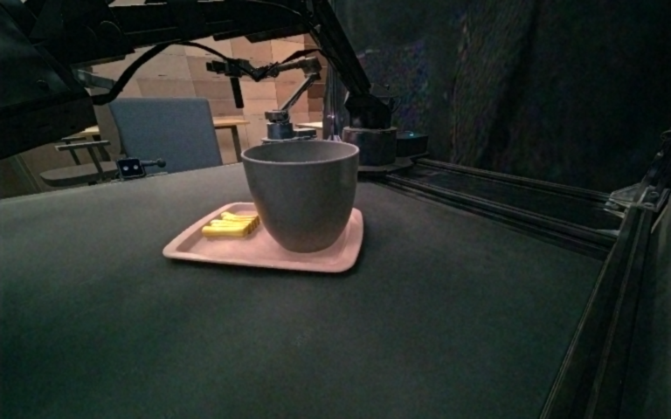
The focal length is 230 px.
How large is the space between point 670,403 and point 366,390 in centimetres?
14.3

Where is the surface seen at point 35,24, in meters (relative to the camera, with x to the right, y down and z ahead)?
(-0.140, -0.086, 0.108)

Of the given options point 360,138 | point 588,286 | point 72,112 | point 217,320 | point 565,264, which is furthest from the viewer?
point 360,138

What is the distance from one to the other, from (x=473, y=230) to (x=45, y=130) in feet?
1.252

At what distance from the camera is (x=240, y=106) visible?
796mm

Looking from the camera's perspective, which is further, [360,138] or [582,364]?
[360,138]

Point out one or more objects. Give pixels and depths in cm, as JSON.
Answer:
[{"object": "yellow fries", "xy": [241, 228], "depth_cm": 28.7}, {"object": "grey container", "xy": [317, 188], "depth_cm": 20.6}]

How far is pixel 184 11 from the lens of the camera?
0.165 m

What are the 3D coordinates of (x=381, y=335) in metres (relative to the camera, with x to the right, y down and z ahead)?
(0.034, 0.093, 0.171)

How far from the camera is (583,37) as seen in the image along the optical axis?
34.1cm

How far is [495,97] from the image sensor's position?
466 mm

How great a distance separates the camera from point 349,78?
16.24 inches

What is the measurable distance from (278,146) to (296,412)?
0.845 ft

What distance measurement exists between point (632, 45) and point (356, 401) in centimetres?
54.0

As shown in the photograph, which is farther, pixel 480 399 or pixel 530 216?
pixel 530 216

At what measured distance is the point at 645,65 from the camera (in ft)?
1.015

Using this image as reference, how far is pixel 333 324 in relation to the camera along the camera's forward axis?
180mm

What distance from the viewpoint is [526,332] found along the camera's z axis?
0.560 feet
